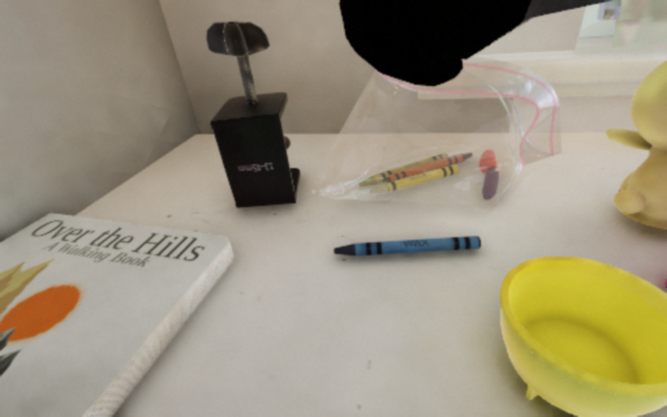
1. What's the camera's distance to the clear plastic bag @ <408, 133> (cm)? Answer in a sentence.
Relative to the camera, the clear plastic bag @ <408, 133> sits at a depth of 23.1 cm.
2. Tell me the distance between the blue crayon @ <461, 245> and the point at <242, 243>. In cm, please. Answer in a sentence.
distance from the blue crayon @ <461, 245> to the point at <242, 243> is roughly 13.9 cm
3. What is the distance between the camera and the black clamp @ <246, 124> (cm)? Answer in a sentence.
The black clamp @ <246, 124> sits 23.3 cm from the camera.
